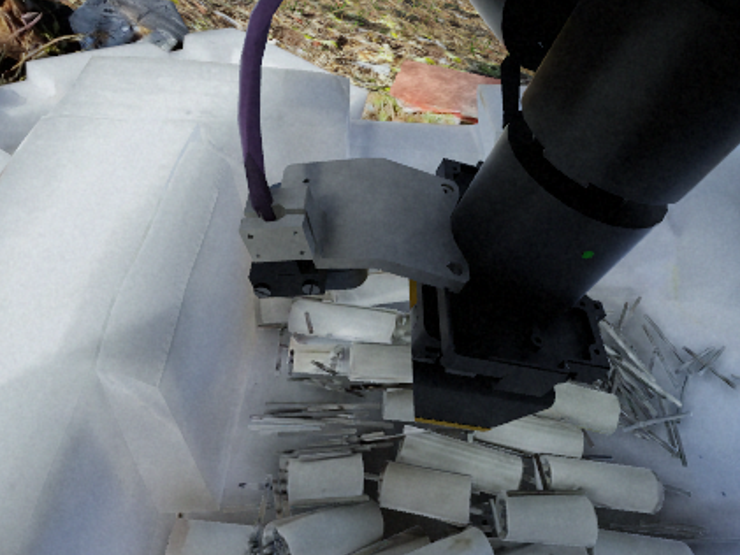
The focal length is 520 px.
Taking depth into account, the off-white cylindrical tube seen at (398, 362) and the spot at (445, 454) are 4.8 cm apart.
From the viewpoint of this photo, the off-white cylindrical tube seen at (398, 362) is 26.6 cm away.
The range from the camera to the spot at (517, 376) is 17.1 cm.
